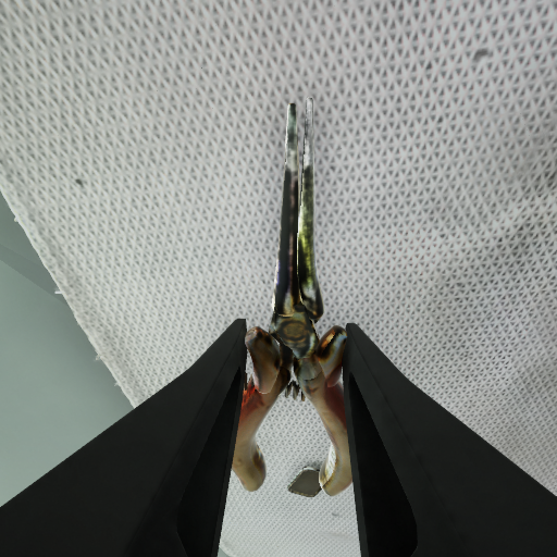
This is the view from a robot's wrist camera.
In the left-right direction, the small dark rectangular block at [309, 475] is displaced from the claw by 0.012 meters right.
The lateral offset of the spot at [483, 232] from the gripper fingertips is 0.063 meters right.
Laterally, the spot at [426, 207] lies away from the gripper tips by 0.042 meters right.
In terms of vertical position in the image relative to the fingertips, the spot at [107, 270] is further up.
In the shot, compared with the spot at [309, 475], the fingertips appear higher.
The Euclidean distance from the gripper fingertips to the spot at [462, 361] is 0.085 meters.
